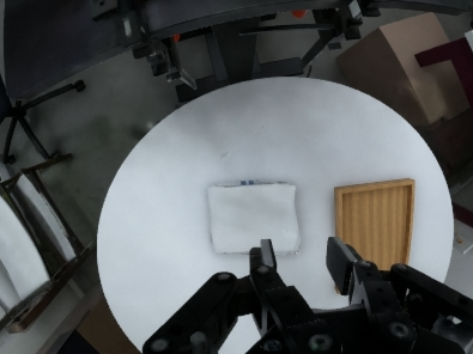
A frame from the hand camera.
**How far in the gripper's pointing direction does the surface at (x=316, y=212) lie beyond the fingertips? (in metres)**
I'd say 0.342 metres.

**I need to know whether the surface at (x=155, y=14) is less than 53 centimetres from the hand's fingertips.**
Yes

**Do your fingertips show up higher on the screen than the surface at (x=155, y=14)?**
No.

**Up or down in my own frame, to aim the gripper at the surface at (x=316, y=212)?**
To aim directly at the surface at (x=316, y=212), the end effector must shift, in its own frame, down.

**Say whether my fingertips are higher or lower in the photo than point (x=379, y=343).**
The fingertips are higher in the photo.

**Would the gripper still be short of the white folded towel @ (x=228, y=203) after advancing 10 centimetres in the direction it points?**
Yes

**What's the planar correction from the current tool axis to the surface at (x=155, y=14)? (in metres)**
In the end effector's frame, pointing the fingers straight at the surface at (x=155, y=14) calls for a shift of 0.119 metres to the left and 0.196 metres up.

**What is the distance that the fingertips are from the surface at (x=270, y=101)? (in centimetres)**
36.7 centimetres, roughly.

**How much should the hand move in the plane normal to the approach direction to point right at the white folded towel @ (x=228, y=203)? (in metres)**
Shift 0.063 metres to the left and 0.055 metres down.

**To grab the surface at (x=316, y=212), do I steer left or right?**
Easy: right.

